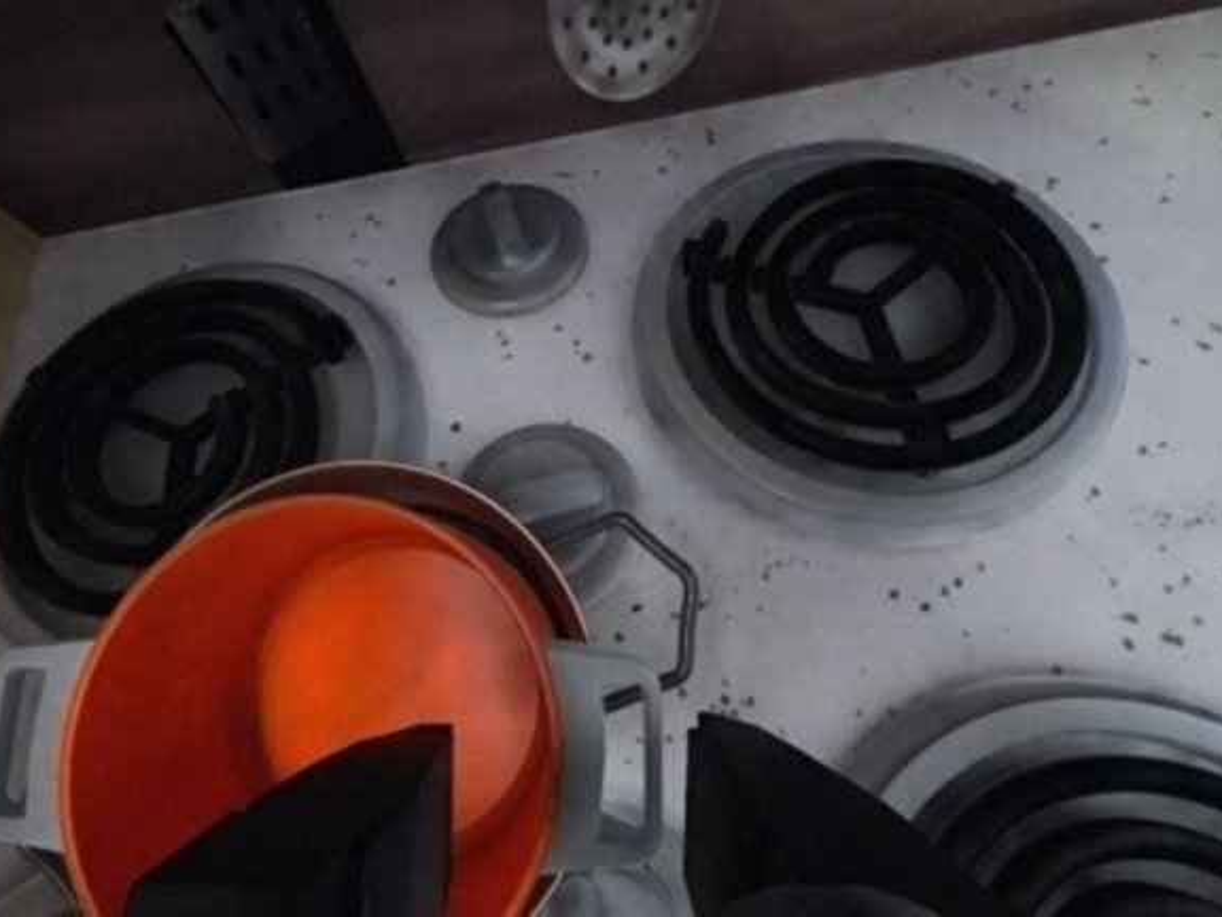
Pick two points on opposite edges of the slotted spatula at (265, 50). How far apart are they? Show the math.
Real size ~ 3.0 cm
Endpoints: (212, 84), (309, 23)
Size in pixels = sqrt((309 - 212)**2 + (84 - 23)**2) = 115 px
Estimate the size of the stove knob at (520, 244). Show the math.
Real size ~ 3.7 cm
Endpoints: (458, 213), (555, 262)
Size in pixels = sqrt((555 - 458)**2 + (262 - 213)**2) = 109 px
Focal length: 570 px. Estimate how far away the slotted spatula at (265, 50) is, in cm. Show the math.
Depth = focal length * real size / size in pixels = 570 * 3.0 / 115 = 14.9 cm
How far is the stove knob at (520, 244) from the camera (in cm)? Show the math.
Depth = focal length * real size / size in pixels = 570 * 3.7 / 109 = 19.3 cm
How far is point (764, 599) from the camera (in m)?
0.14
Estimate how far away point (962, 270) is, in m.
0.15
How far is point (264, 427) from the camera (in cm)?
15.5
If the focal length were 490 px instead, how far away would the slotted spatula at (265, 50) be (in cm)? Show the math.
Depth = focal length * real size / size in pixels = 490 * 3.0 / 115 = 12.8 cm
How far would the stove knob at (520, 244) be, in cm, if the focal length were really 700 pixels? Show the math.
Depth = focal length * real size / size in pixels = 700 * 3.7 / 109 = 23.8 cm
